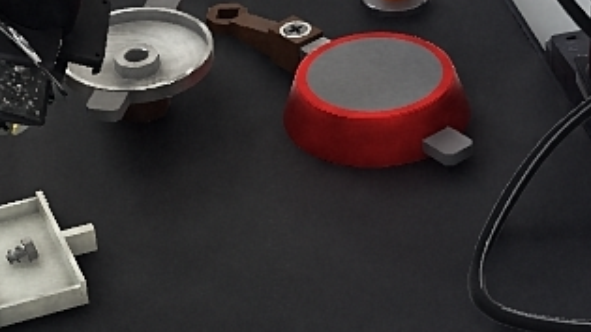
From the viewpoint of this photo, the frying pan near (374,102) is one hundred sixty-eight centimetres away.
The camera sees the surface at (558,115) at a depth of one hundred seventy-two centimetres.
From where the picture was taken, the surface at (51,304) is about one hundred fifty-five centimetres away.
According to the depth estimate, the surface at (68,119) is one hundred seventy-six centimetres from the camera.
